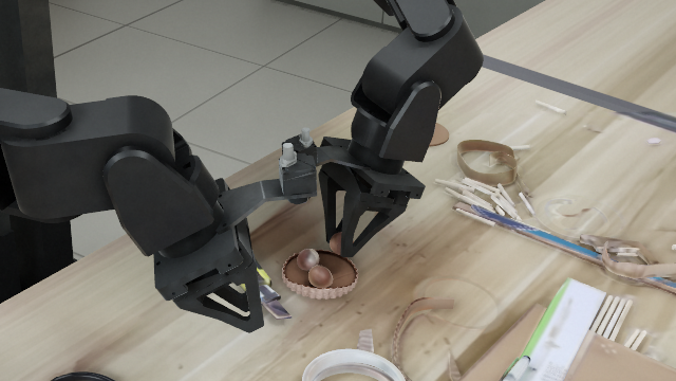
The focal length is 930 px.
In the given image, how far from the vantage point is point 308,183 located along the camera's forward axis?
683 mm

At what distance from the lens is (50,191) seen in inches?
24.74

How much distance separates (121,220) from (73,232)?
1.723 meters

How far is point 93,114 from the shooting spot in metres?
0.642

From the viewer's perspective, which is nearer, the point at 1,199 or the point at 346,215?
the point at 1,199

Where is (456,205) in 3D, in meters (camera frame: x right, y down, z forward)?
(0.140, 0.018, 1.101)

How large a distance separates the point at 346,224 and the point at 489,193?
0.279 metres

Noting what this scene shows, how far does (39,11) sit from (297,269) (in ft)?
1.584

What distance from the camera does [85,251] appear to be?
2224mm

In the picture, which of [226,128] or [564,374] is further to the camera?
[226,128]

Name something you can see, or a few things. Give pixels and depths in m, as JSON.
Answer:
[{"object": "white tape roll", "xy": [339, 366], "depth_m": 0.838}, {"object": "brown ball", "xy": [321, 274], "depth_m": 0.936}, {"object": "blue strip", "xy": [503, 224], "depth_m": 1.069}]

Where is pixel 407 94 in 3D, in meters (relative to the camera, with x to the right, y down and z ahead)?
(0.064, -0.088, 0.862)

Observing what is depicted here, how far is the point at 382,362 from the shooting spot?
832 millimetres

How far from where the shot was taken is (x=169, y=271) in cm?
67.2

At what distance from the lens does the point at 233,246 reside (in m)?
0.660

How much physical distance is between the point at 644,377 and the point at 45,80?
807 mm

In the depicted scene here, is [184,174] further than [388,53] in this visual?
No

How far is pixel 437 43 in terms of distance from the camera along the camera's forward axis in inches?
34.05
